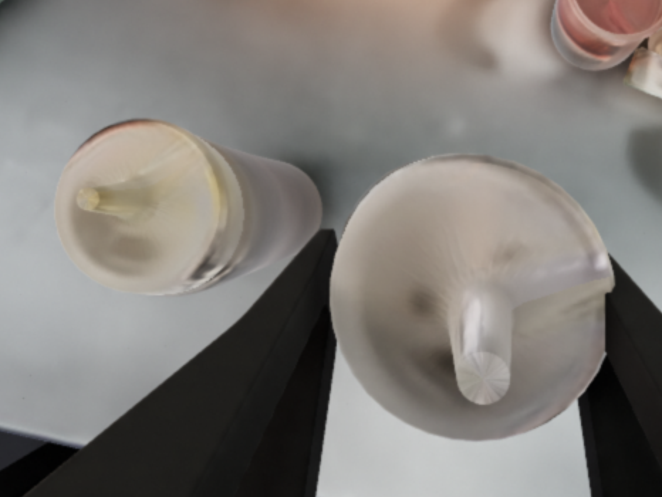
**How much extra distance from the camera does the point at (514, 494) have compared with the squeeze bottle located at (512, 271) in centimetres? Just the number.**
23.2

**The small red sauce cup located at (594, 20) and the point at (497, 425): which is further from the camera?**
small red sauce cup located at (594, 20)

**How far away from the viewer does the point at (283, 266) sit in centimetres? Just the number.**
33.8

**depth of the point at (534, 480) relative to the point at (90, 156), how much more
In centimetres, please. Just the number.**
13.3

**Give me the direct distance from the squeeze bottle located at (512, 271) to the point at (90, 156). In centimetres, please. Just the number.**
13.7

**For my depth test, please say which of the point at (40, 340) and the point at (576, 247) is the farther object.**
point at (40, 340)

